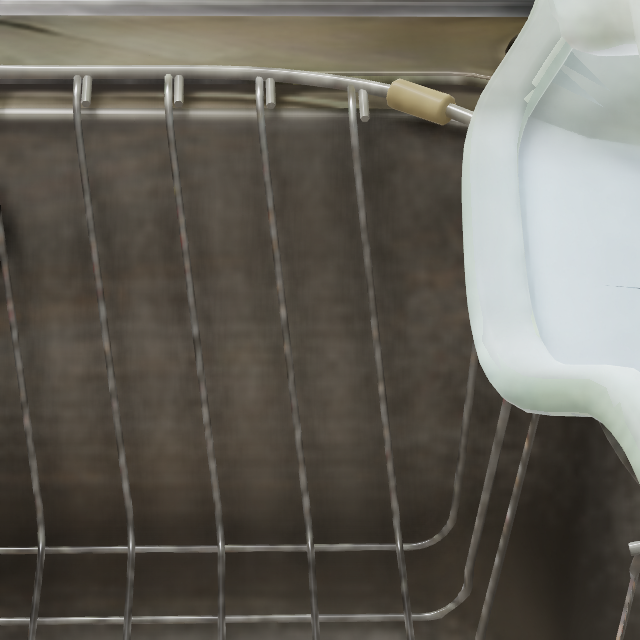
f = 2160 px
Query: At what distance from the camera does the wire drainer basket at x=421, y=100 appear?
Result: ~544 millimetres
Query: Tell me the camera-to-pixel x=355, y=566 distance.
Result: ~624 millimetres
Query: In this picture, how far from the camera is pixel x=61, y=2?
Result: ~605 millimetres
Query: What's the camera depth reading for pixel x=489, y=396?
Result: ~585 millimetres
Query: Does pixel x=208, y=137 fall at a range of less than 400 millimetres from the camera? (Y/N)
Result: N
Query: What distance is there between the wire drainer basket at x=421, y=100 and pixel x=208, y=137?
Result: ~57 millimetres
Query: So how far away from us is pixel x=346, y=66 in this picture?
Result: ~575 millimetres
